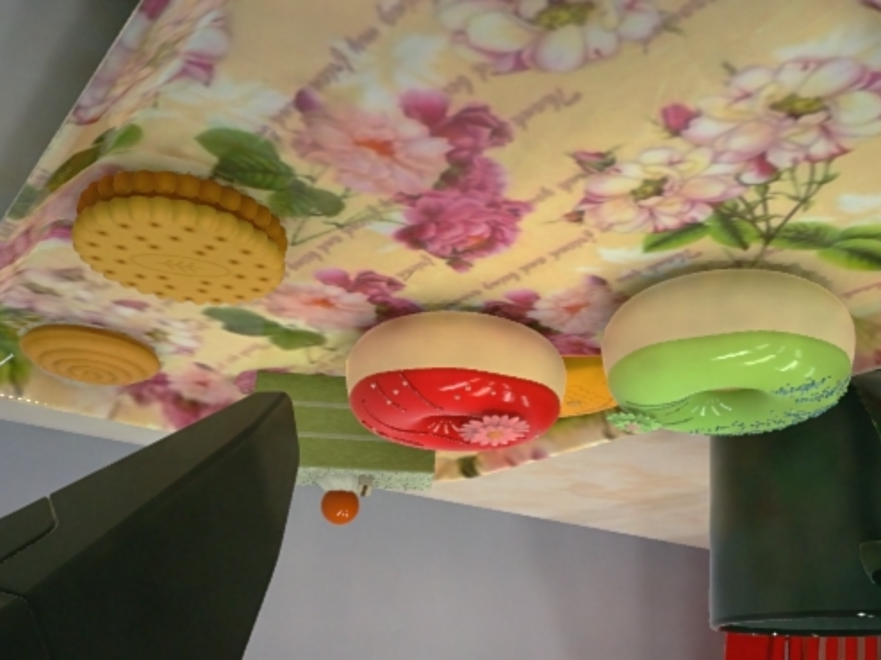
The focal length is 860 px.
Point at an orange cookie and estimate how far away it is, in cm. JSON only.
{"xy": [102, 359], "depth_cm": 27.3}
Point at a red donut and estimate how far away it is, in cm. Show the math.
Location: (457, 361)
Edges: (345, 380), (566, 380)
Apparent span = 566 - 345 = 221 px
Actual span: about 6.7 cm
Depth = focal length * actual span / apparent span = 860 * 6.7 / 221 = 26.1 cm
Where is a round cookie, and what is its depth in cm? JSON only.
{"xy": [152, 252], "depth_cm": 19.9}
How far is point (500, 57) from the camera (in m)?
0.154
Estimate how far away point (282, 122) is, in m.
0.172
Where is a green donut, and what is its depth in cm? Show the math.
Location: (751, 336)
Edges: (601, 352), (854, 352)
Apparent span = 854 - 601 = 253 px
Actual span: about 6.7 cm
Depth = focal length * actual span / apparent span = 860 * 6.7 / 253 = 22.8 cm
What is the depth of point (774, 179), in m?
0.189
